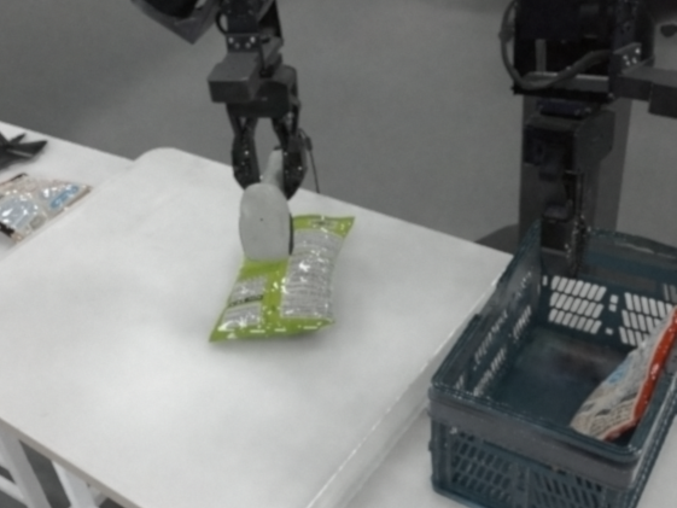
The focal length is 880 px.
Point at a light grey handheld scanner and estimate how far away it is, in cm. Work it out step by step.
Pixel: (266, 200)
Edges: (239, 207), (286, 201)
Size in the image = √((286 - 239)² + (207 - 201)²) = 47 px
Actual size ≈ 6.1 cm
Depth = focal length × actual size / size in the image = 880 × 6.1 / 47 = 114.2 cm
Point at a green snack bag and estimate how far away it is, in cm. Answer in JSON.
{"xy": [280, 293], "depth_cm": 115.8}
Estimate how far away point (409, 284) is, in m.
1.23
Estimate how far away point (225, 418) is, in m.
1.08
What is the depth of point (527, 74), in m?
0.83
